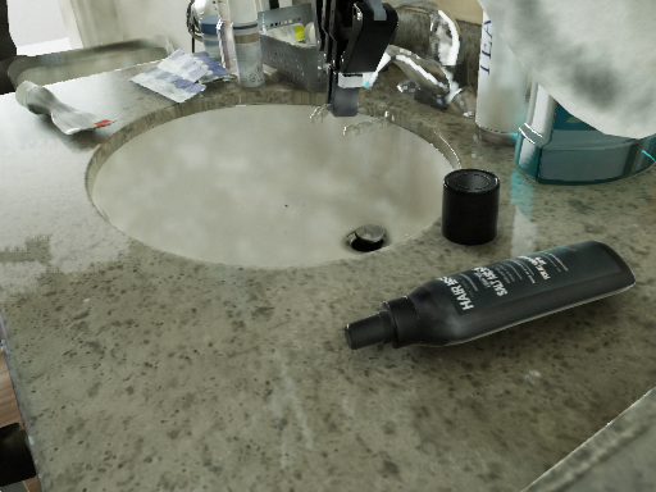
So how far is the toothpaste tube near 49,106 from the chrome faucet near 428,87, in centimetres? A rough figure will do. Reply in plain English.
Answer:
In the real scene, the toothpaste tube near 49,106 and the chrome faucet near 428,87 are separated by 45 cm, point to point.
Is the black small cap near 459,206 more distant from the camera than 100 cm? Return a boolean.
Answer:
false
Which would the camera see as farther away: the point at 643,402 or the point at 44,136? Reply in plain English.
Answer:
Of the point at 643,402 and the point at 44,136, the one with the larger depth is the point at 44,136.
From where this photo was taken, how far away is the chrome faucet near 428,87, in centimetres? A rough figure will do. Reply in plain English.
Answer:
The scene depth at the chrome faucet near 428,87 is 68 cm.
Depth reading at the toothpaste tube near 49,106, in centimetres? A rough figure will do. Reply in plain English.
Answer:
The camera is separated from the toothpaste tube near 49,106 by 72 cm.
distance from the black small cap near 459,206 to the point at 651,9, in centimetres? A rough figure will do. Reply in plain English.
Answer:
Measured in 3D, the distance from the black small cap near 459,206 to the point at 651,9 is 29 cm.
The point at 479,464: less than 19 cm from camera? Return a boolean.
Answer:
false
